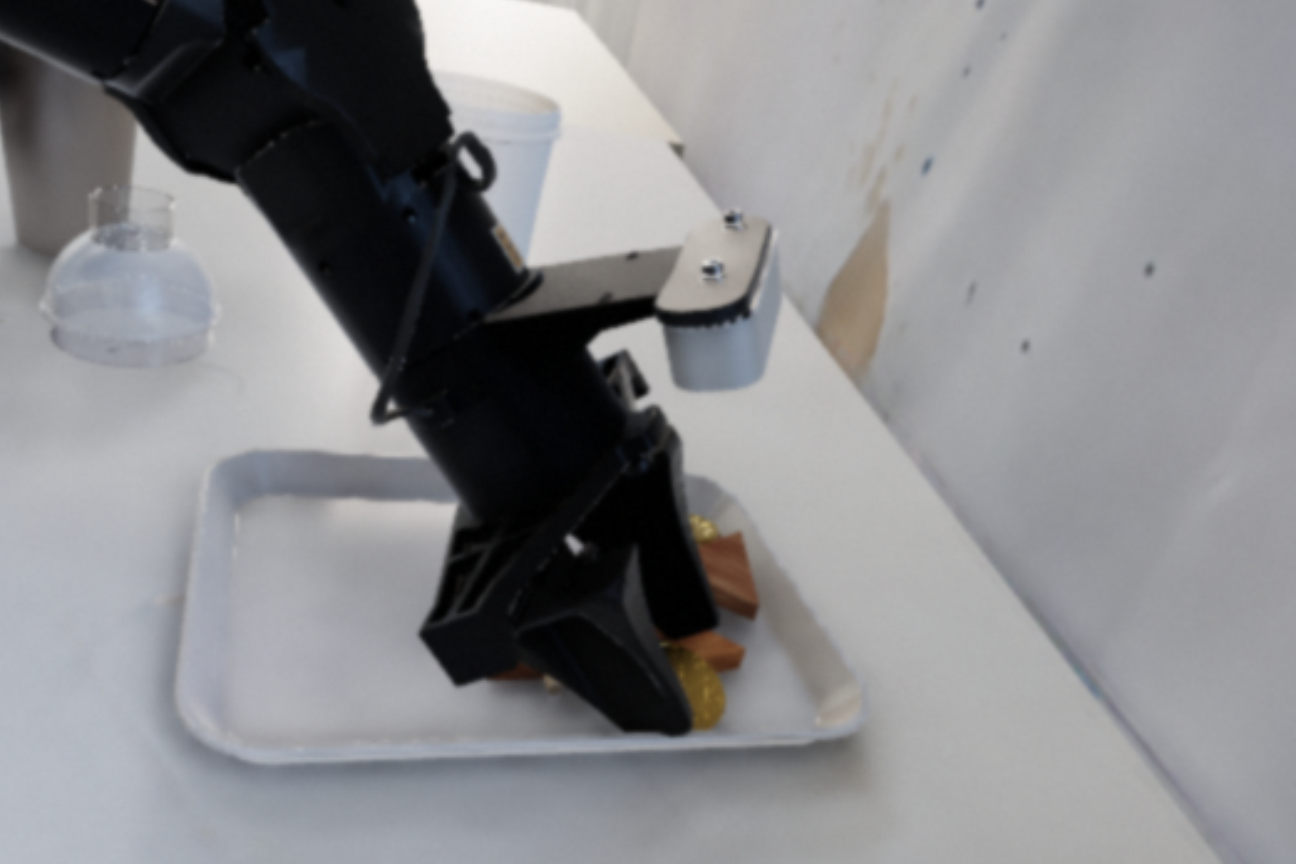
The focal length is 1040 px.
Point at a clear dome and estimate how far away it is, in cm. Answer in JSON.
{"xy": [98, 291], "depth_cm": 49.8}
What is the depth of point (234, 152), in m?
0.287
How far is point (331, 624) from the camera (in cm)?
37.1
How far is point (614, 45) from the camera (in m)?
2.015
